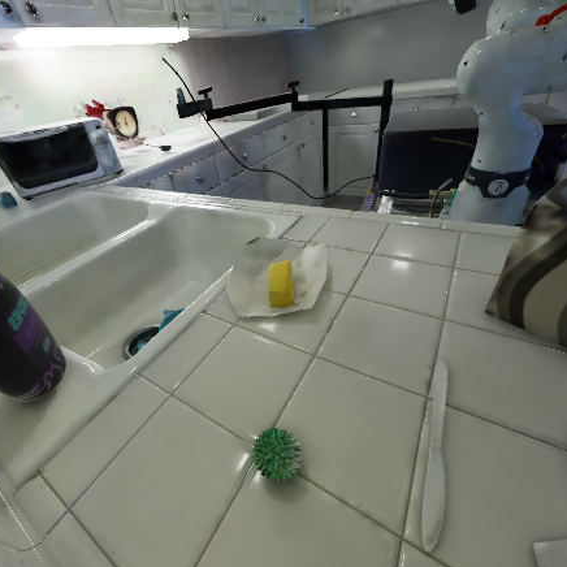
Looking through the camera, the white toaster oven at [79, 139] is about 956mm away.
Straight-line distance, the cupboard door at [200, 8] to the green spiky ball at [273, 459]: 2125mm.
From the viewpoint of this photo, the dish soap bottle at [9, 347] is 250mm away.
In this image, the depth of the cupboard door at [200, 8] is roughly 1509mm.
